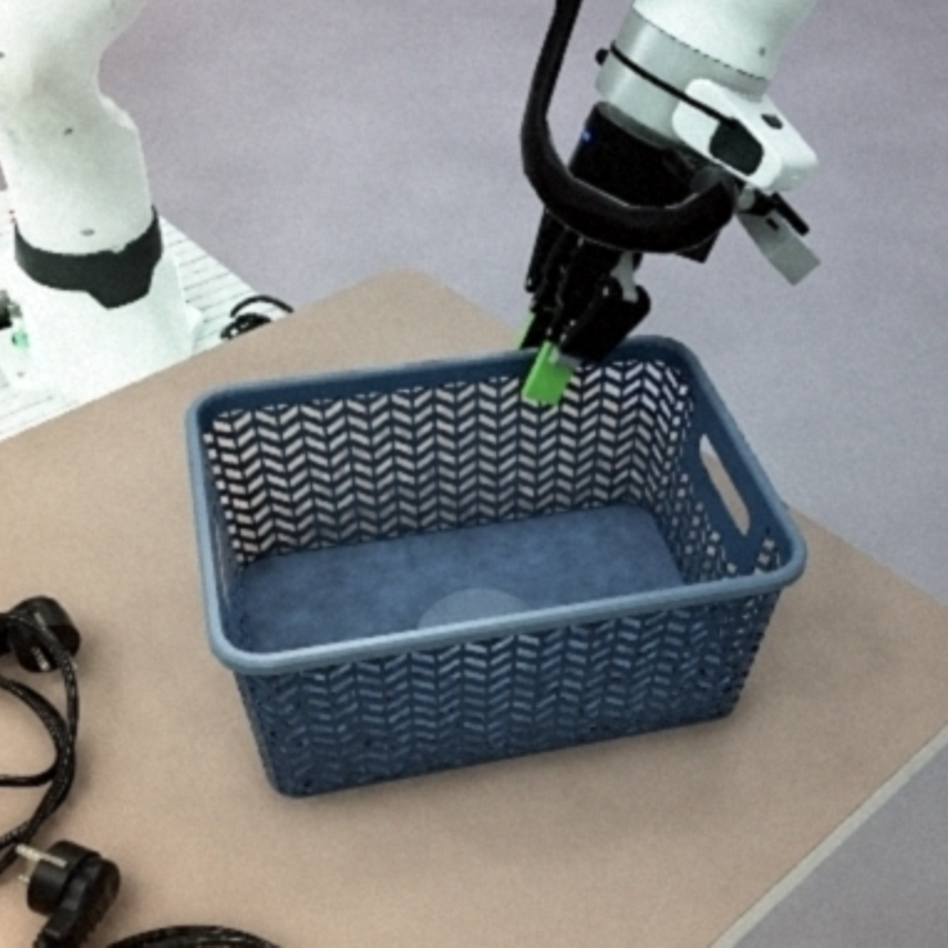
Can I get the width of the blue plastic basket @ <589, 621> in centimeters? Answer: Approx. 31 centimeters.
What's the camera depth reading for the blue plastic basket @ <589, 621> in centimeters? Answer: Approx. 69 centimeters.
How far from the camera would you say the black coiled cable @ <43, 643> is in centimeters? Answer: Approx. 80 centimeters.
